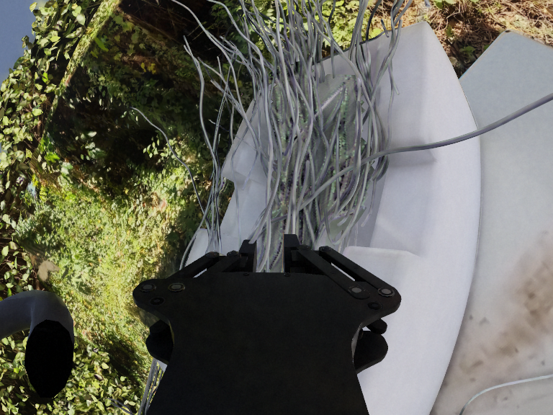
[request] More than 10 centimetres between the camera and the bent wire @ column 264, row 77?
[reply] yes
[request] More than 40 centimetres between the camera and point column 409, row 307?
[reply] no
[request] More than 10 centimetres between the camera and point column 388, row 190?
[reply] yes
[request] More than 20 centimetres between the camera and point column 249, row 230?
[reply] yes
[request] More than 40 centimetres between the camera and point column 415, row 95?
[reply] no
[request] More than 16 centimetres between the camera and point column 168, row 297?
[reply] no
